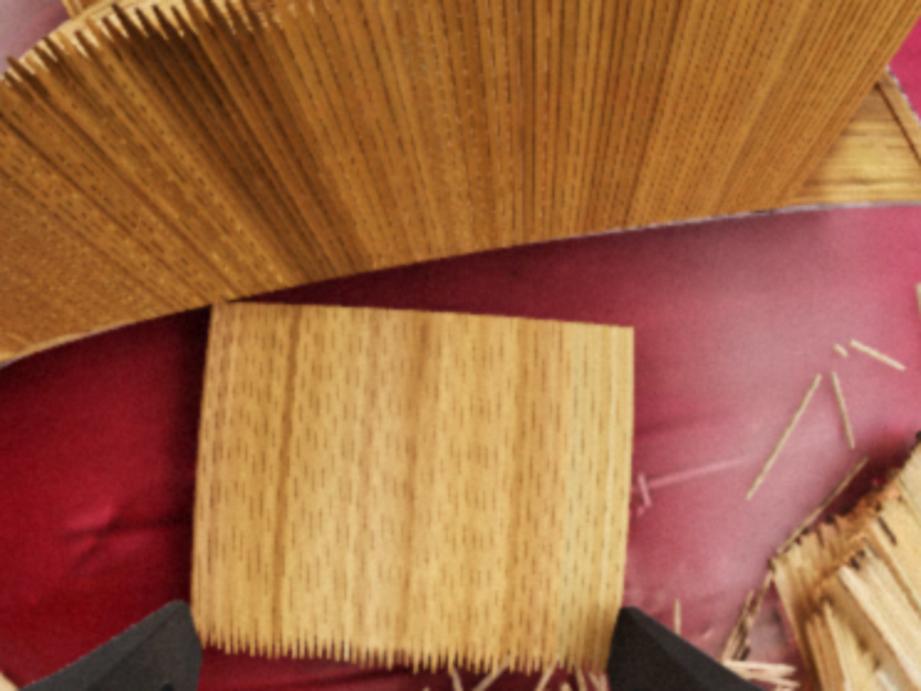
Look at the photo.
the light brown wooden panel located at (360, 479) width estimate (inches): 3.1
the light brown wooden panel located at (360, 479) distance to camera (inches): 4.2
